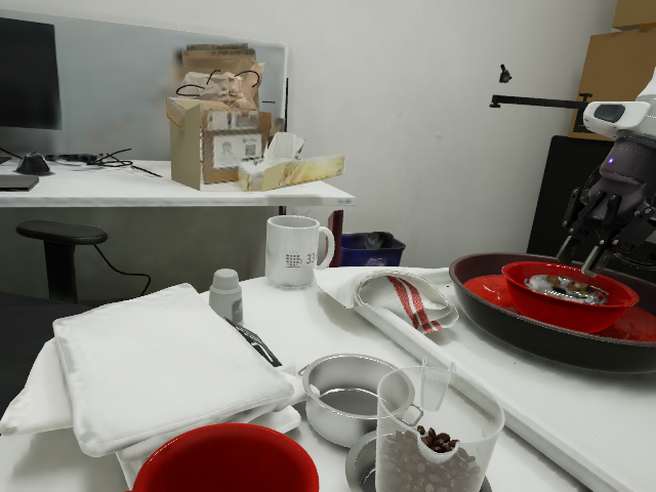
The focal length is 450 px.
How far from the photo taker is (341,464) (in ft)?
1.173

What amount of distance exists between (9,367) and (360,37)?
6.306 ft

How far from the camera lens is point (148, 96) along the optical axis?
1837 mm

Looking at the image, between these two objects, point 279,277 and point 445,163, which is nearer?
point 279,277

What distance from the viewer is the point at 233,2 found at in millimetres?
1866

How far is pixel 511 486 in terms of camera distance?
35.4 cm

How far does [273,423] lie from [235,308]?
20.1 centimetres

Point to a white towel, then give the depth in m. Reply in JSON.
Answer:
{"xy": [373, 287], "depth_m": 0.587}

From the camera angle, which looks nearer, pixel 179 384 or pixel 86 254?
pixel 179 384

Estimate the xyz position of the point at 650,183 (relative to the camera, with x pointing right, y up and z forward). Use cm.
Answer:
(38.8, 7.5, 56.0)

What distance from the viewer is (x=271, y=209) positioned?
2.195 m

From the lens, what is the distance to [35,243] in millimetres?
1848

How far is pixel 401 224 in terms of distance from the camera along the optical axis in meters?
2.503

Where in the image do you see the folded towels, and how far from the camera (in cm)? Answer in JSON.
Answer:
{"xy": [168, 351], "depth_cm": 36.4}

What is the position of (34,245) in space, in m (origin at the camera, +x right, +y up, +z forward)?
(-1.247, 0.002, 1.849)

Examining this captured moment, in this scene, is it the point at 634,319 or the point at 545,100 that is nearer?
the point at 634,319

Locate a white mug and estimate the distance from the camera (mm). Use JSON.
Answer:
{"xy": [296, 262], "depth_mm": 683}

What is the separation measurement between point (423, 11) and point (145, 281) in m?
1.852

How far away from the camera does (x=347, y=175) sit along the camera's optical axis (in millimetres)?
2295

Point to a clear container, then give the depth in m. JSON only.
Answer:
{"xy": [406, 407], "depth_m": 0.349}

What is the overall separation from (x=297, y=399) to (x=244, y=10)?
1.903m
